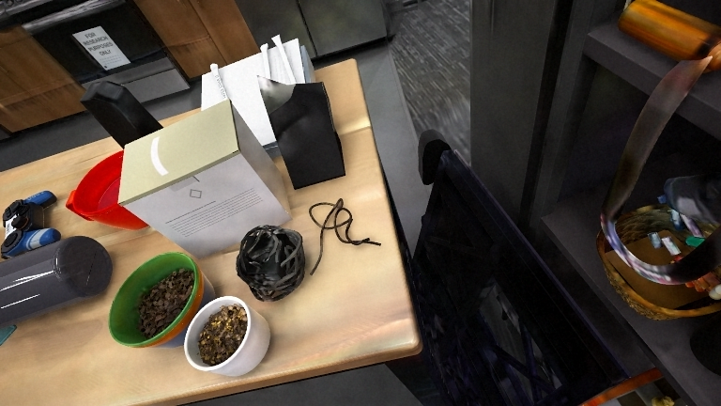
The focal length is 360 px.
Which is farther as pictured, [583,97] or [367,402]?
[367,402]

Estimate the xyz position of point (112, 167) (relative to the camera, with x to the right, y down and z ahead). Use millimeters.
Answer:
(-440, -62, 634)

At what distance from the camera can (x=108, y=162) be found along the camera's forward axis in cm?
62.6

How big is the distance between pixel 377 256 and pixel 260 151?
0.23 metres

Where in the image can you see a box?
[198,193]

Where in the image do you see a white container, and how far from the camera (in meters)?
(245, 352), 0.389 meters

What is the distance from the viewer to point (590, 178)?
697 mm

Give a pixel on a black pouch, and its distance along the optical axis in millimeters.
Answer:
(321, 163), 556 millimeters

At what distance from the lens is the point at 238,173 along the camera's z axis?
442 millimetres

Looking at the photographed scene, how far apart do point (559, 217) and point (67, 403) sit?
836mm

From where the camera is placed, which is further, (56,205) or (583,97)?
(56,205)

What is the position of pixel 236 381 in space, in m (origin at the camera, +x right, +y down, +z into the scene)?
(-0.146, 0.208, 0.419)

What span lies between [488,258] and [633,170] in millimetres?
363

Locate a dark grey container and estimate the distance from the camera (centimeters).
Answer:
(52,273), 48.5 centimeters

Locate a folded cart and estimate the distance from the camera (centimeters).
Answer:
(470, 249), 81.3 centimeters

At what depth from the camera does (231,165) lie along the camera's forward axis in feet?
1.41

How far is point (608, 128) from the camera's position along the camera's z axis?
23.48 inches

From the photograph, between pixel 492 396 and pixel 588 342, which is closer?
pixel 588 342

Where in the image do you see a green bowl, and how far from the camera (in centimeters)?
(124, 303), 46.4 centimeters

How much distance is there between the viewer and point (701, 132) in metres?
0.70

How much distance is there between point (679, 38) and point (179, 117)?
836 millimetres

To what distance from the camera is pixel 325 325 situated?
42.9 centimetres

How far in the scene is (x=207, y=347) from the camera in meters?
0.41
